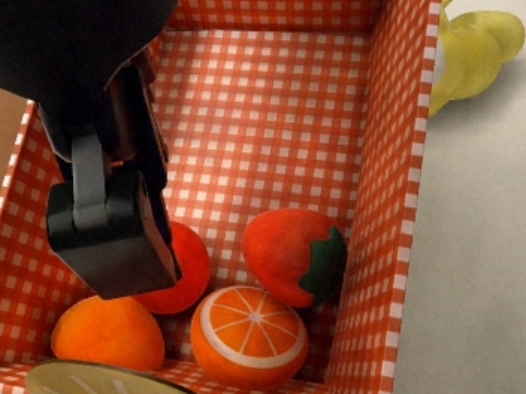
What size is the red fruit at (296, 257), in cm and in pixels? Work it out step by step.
Real span ≈ 5.1 cm
Endpoints: (243, 257), (347, 257)
Span in the image = 347 − 243 = 104 px
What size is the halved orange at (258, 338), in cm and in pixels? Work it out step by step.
Real span ≈ 5.5 cm
Endpoints: (191, 338), (307, 338)
Span in the image = 307 − 191 = 116 px
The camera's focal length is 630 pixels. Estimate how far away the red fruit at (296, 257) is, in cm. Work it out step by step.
Distance from the camera = focal length × real span / span in the image = 630 × 5.1 / 104 = 30.9 cm
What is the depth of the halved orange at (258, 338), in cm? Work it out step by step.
Distance from the camera = focal length × real span / span in the image = 630 × 5.5 / 116 = 29.9 cm
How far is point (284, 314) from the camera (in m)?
0.302
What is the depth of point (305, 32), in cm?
37.3
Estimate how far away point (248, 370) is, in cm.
27.8
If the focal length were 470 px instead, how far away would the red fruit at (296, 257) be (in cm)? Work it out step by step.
Distance from the camera = focal length × real span / span in the image = 470 × 5.1 / 104 = 23.0 cm
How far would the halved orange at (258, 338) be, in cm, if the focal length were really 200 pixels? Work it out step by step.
Distance from the camera = focal length × real span / span in the image = 200 × 5.5 / 116 = 9.5 cm
